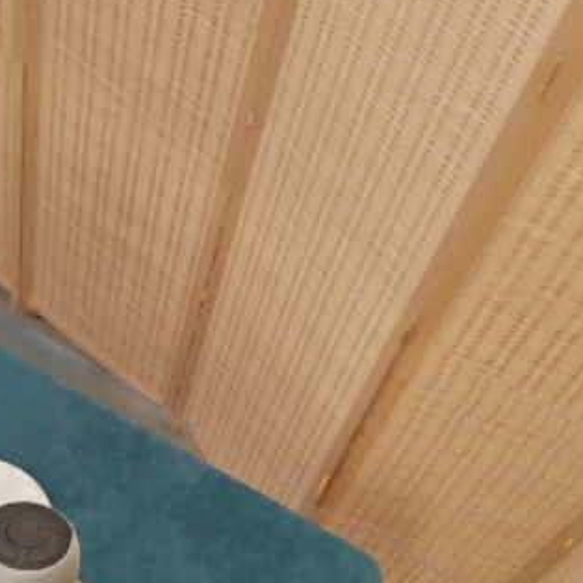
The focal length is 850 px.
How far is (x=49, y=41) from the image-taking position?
1.818 m

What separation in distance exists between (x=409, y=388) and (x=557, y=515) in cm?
43.8

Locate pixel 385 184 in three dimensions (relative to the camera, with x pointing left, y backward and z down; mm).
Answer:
(-144, -1294, -155)

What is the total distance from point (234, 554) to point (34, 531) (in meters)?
0.491

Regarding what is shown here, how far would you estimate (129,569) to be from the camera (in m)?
1.131

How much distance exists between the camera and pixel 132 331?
211.9cm

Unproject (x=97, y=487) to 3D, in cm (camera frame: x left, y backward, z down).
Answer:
(26.0, -120.6, 27.2)

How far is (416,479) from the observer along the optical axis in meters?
1.541

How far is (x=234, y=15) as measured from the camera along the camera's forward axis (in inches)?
59.33

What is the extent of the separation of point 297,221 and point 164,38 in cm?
40.1

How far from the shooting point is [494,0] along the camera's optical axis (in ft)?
3.449

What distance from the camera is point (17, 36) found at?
1.862 m

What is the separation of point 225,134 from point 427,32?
0.564 metres

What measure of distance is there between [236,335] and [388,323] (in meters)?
0.527

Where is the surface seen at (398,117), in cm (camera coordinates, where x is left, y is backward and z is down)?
(-15.6, -124.2, -24.1)

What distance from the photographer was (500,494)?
1524 mm

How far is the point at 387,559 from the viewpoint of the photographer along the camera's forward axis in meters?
1.758
